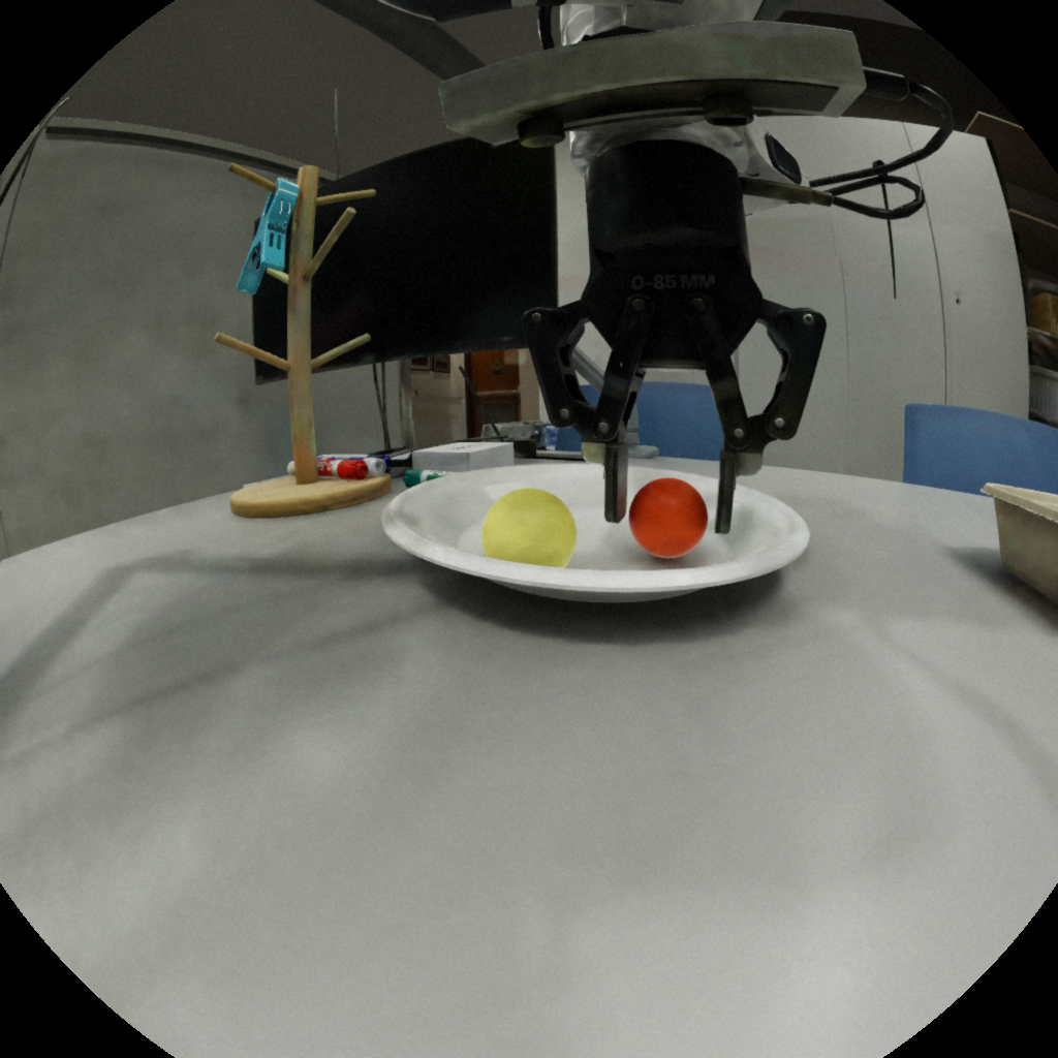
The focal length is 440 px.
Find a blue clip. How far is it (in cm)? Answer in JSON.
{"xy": [250, 279], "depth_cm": 32.0}
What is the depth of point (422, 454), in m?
0.46
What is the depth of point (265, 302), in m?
0.69
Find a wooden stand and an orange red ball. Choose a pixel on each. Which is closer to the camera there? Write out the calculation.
Wooden stand: pixel (271, 503), depth: about 31.6 cm
Orange red ball: pixel (664, 520), depth: about 19.1 cm
Compare the depths: 19.1 < 31.6
Closer to the camera: orange red ball
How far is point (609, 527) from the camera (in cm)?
26.5
